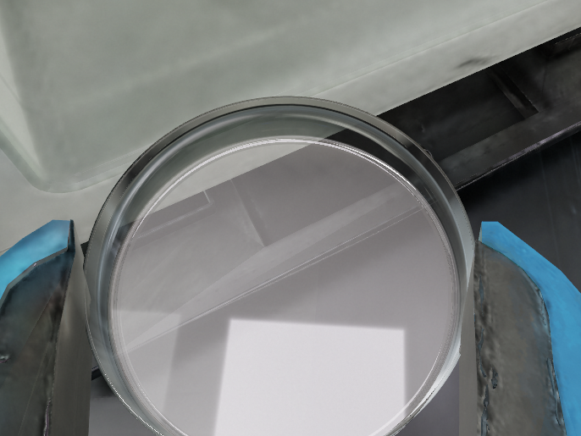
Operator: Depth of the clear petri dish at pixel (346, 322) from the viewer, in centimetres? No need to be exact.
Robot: 15 centimetres
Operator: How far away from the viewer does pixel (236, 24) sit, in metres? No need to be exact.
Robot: 0.22 metres
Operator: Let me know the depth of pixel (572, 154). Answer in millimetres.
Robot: 274 millimetres
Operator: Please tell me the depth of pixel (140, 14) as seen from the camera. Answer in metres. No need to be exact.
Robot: 0.22 metres
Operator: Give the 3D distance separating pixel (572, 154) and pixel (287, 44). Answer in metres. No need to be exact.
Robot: 0.15 metres
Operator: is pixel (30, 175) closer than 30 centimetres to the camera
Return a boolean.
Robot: true
